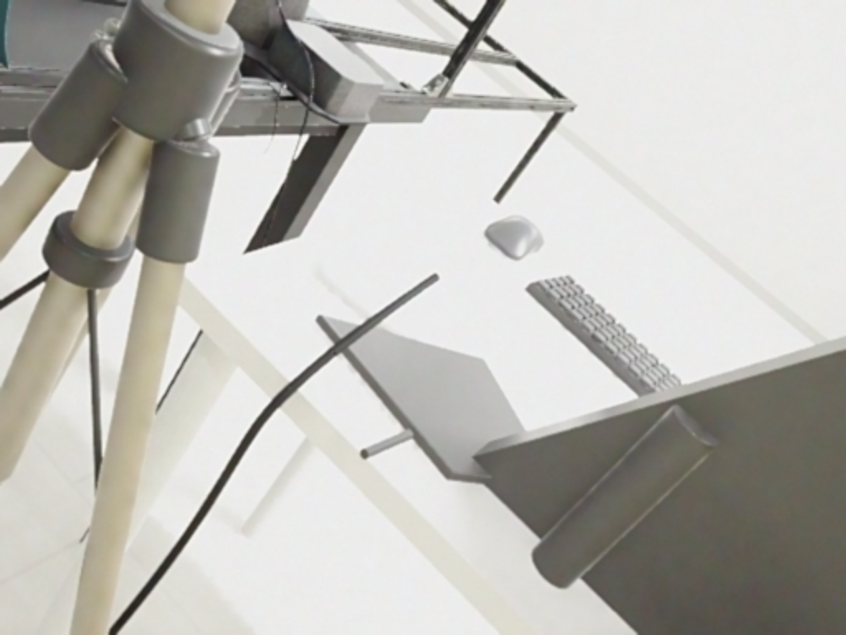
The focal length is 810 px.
Width-wise, the mouse at column 516, row 245 comes in at 60 millimeters.
